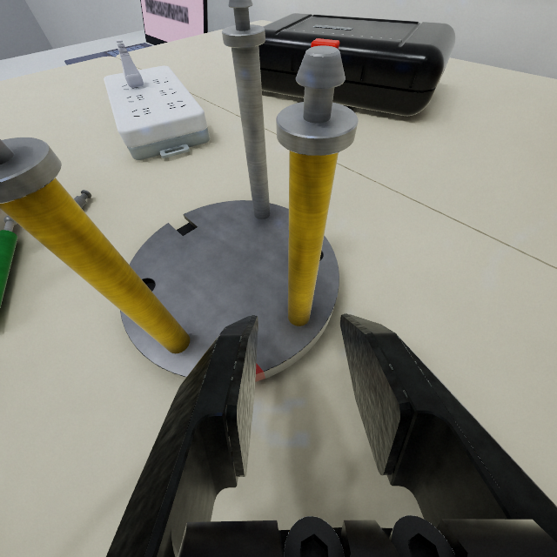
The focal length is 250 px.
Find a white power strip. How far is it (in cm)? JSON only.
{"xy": [142, 127], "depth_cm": 23.8}
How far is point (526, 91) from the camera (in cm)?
33.4
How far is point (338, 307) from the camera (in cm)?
15.4
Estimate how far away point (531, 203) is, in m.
0.205
